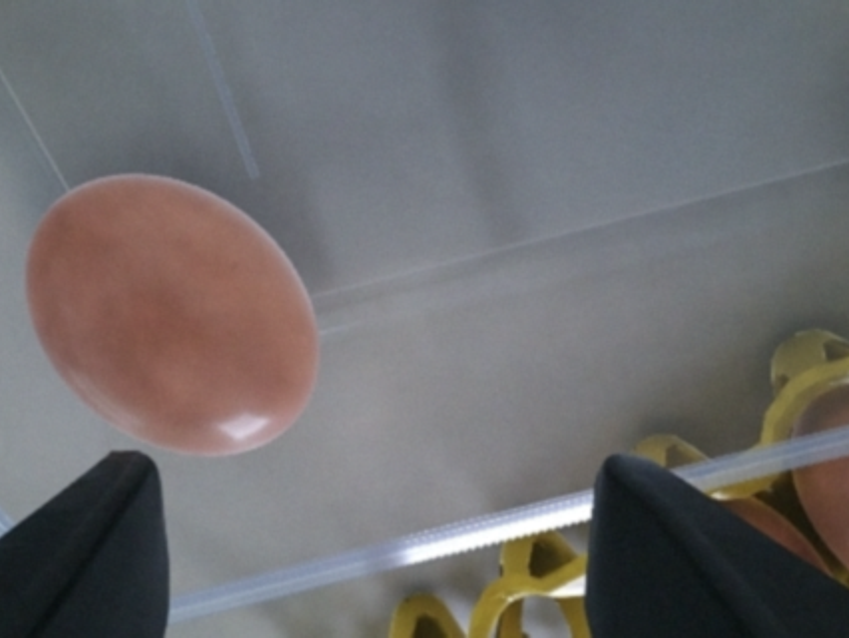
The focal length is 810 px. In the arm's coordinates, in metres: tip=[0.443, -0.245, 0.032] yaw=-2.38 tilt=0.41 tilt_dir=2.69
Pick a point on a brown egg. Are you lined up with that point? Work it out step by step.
Brown egg: at (126, 314)
Going straight down, the gripper lands at: (314, 178)
Offset right in the image ~ -0.030 m
Offset up in the image ~ 0.003 m
Image right, in the arm's axes = (cos(yaw), sin(yaw)) = (cos(-2.38), sin(-2.38)) = (-0.724, -0.690)
Image up, in the arm's axes = (-sin(yaw), cos(yaw)) = (0.690, -0.724)
Move = offset right * image right + offset up * image up = -0.030 * (-0.724, -0.690) + 0.003 * (0.690, -0.724) = (0.024, 0.019) m
Goal = tip + move = (0.443, -0.245) + (0.024, 0.019) = (0.467, -0.226) m
Length of the move = sqrt(0.024**2 + 0.019**2) = 0.031 m
Lined up (within 0.02 m)? 0.031 >= 0.02, so no
